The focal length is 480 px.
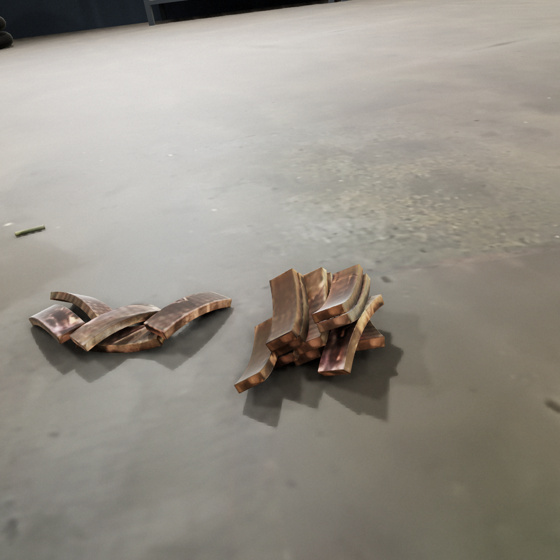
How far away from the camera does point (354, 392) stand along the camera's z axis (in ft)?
0.913

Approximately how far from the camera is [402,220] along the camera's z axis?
45.2 centimetres

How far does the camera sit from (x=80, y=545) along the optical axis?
0.220m

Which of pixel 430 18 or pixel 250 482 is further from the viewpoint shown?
pixel 430 18

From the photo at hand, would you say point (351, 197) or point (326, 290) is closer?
point (326, 290)

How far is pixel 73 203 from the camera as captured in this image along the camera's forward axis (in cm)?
59.0

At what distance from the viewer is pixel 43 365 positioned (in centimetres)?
33.2

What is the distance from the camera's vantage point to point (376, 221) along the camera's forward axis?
0.457 meters

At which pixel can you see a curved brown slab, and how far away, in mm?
[283,300], 317 mm

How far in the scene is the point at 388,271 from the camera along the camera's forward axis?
38.2 centimetres

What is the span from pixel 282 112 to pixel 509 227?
53.7cm

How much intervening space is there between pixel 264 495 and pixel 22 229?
0.445 meters

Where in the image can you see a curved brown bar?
[211,302]

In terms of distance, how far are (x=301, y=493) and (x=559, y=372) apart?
163mm

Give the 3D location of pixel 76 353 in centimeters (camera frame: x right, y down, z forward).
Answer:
(-14.3, 5.2, 33.9)

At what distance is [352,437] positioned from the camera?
25.2 cm

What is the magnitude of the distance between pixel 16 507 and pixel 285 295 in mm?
186

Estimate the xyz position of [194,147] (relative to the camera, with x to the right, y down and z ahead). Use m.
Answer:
(-0.129, -0.201, 0.731)

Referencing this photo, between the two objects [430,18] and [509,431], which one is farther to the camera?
[430,18]
